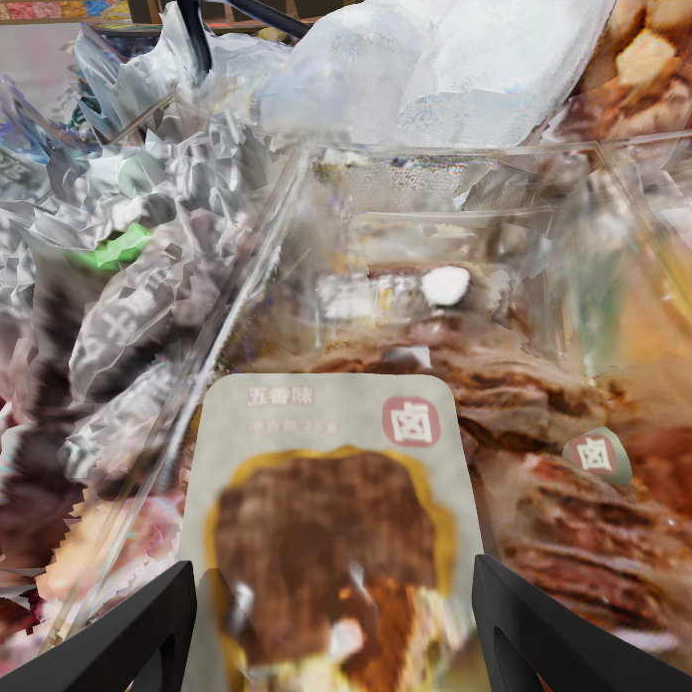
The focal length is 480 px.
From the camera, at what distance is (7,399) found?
0.181 m

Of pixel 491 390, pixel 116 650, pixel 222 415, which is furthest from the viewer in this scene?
pixel 491 390

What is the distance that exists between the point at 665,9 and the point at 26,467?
0.935 ft

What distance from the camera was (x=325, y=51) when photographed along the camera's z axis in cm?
18.8

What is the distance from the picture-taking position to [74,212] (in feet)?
0.729

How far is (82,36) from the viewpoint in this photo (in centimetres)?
32.3

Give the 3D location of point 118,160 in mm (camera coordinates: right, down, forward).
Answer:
(-106, -86, 224)

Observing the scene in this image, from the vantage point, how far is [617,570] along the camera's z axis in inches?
5.61

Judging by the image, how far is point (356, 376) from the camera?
14.8 cm

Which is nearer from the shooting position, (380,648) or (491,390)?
(380,648)

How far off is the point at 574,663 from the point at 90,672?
67 millimetres

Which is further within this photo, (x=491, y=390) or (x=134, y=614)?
(x=491, y=390)

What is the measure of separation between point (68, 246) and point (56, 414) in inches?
2.51

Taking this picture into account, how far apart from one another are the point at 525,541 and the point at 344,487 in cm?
6.4

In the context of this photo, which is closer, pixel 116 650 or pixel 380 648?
pixel 116 650

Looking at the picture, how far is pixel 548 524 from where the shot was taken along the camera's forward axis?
152 millimetres

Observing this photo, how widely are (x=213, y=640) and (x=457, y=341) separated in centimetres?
12.3

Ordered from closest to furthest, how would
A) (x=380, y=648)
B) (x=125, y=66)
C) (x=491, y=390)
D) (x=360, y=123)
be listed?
(x=380, y=648) < (x=491, y=390) < (x=360, y=123) < (x=125, y=66)

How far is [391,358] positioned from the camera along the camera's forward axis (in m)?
0.178

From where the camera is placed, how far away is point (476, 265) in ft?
0.635

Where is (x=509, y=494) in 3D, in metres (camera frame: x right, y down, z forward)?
(0.054, 0.049, 0.158)

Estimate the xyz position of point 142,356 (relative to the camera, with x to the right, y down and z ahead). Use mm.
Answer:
(-76, 4, 179)
